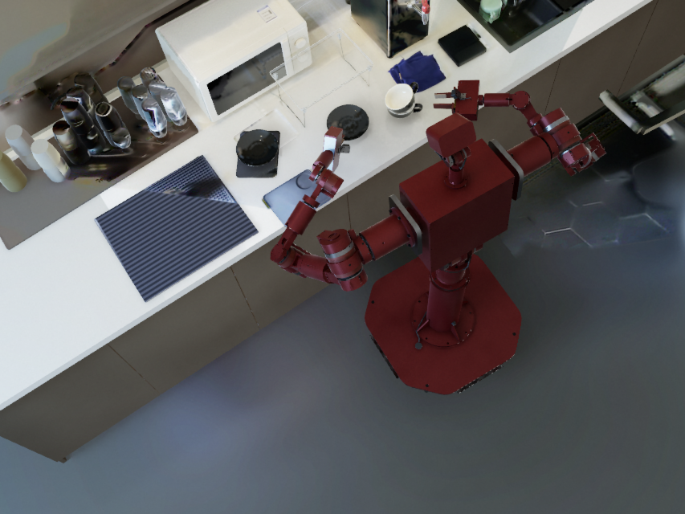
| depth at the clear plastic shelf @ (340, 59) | 2.88 metres. |
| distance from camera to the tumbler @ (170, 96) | 2.76 metres. |
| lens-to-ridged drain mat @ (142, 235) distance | 2.78 metres. |
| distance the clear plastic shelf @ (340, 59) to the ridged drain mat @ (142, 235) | 0.94 metres. |
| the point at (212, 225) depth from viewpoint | 2.78 metres. |
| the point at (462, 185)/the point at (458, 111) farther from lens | The point at (458, 111). |
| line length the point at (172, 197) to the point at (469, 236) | 1.07 metres. |
